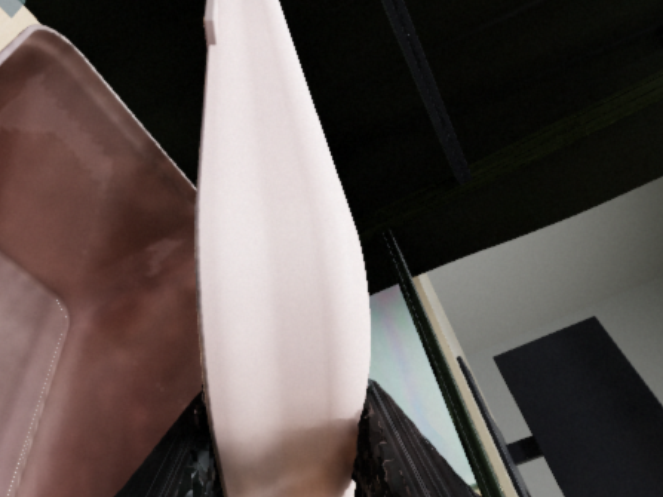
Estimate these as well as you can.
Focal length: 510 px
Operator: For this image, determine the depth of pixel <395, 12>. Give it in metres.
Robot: 1.17
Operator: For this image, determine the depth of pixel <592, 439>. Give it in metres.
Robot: 1.63
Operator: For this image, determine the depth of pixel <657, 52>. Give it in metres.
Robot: 1.59
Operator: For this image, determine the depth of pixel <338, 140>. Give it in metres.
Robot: 1.75
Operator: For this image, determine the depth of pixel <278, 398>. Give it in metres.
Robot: 0.07
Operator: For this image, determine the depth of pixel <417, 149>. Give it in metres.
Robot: 1.82
